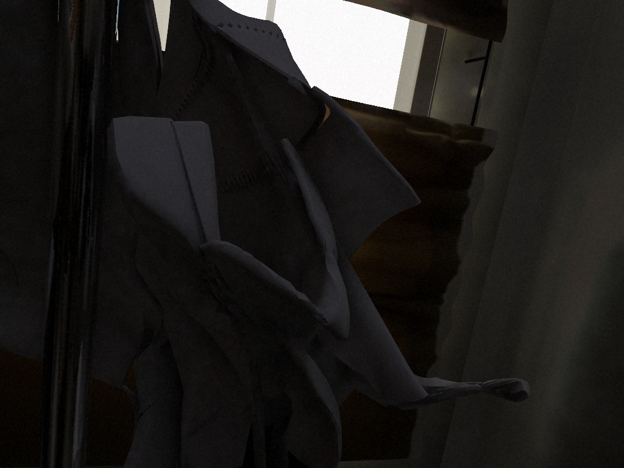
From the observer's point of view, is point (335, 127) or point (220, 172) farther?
point (220, 172)

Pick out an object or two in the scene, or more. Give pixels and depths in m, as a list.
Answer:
- clothes hanging rack [77,172]: 0.188 m

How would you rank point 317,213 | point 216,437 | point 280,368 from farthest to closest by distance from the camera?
point 216,437 → point 280,368 → point 317,213

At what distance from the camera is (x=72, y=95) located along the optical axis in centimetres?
18.1

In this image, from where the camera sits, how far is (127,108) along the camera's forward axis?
21.8 centimetres

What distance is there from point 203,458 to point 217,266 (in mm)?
197

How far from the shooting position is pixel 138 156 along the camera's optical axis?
76mm

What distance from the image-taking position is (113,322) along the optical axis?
27.7 cm

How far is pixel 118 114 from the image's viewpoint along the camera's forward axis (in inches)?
8.56

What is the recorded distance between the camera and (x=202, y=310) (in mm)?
178

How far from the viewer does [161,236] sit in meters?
0.078

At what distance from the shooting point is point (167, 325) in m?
0.238

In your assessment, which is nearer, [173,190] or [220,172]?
[173,190]

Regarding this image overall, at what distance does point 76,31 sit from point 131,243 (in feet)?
0.353

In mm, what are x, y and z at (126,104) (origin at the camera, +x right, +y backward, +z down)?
(-81, -217, -56)

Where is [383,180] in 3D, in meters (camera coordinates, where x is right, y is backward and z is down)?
(0.015, -0.106, -0.012)

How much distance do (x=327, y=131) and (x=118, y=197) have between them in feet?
0.505

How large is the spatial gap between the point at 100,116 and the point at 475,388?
15.8cm
